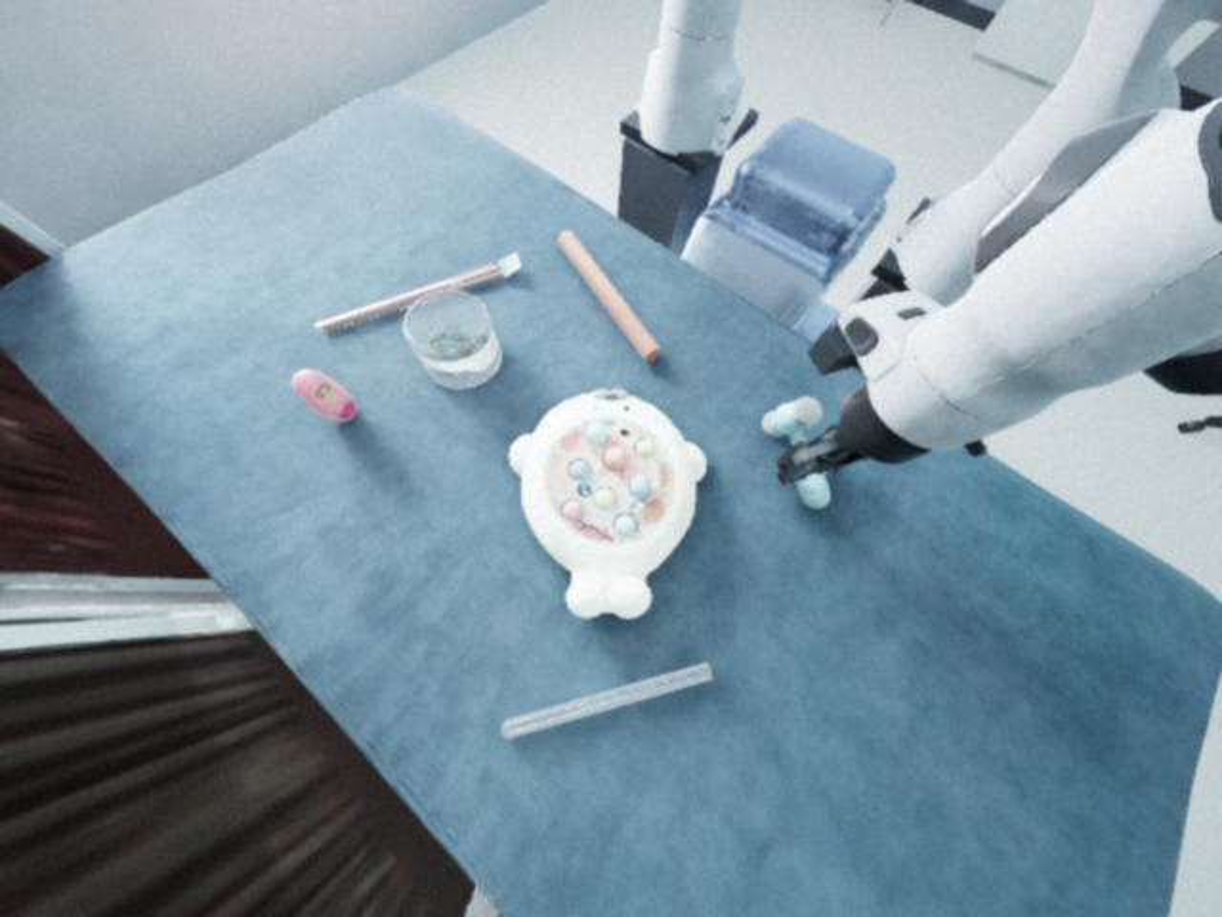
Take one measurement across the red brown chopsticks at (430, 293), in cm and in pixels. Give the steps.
Real size ≈ 27.8 cm
Endpoints: (319, 333), (518, 262)
Apparent size = √((518 − 319)² + (333 − 262)²) = 211 px
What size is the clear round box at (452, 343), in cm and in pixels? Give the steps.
Real size ≈ 11.0 cm
Endpoints: (435, 292), (466, 383)
Apparent size = √((466 − 435)² + (383 − 292)²) = 96 px
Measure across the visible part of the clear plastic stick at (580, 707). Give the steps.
Real size ≈ 20.3 cm
Endpoints: (502, 730), (711, 670)
Apparent size = √((711 − 502)² + (730 − 670)²) = 217 px
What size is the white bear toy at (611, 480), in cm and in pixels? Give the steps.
Real size ≈ 21.5 cm
Endpoints: (572, 397), (654, 569)
Apparent size = √((654 − 572)² + (569 − 397)²) = 191 px
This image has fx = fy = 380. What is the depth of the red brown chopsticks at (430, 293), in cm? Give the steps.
Distance = focal length × real size / apparent size = 380 × 27.8 / 211 = 50.1 cm
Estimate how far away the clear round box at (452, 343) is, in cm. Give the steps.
Distance = focal length × real size / apparent size = 380 × 11.0 / 96 = 43.5 cm
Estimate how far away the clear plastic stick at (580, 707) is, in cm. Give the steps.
Distance = focal length × real size / apparent size = 380 × 20.3 / 217 = 35.5 cm
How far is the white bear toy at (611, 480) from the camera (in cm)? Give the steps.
Distance = focal length × real size / apparent size = 380 × 21.5 / 191 = 42.8 cm
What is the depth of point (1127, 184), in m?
0.16
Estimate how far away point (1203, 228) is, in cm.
14.2
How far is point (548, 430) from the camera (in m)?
0.42
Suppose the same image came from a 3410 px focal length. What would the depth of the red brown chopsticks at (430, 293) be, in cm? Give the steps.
Distance = focal length × real size / apparent size = 3410 × 27.8 / 211 = 449.3 cm
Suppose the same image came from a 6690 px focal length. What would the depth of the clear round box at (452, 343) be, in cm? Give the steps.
Distance = focal length × real size / apparent size = 6690 × 11.0 / 96 = 766.6 cm
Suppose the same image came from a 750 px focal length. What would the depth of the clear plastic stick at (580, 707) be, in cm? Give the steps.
Distance = focal length × real size / apparent size = 750 × 20.3 / 217 = 70.2 cm
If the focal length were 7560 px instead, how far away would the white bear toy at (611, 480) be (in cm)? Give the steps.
Distance = focal length × real size / apparent size = 7560 × 21.5 / 191 = 851.0 cm
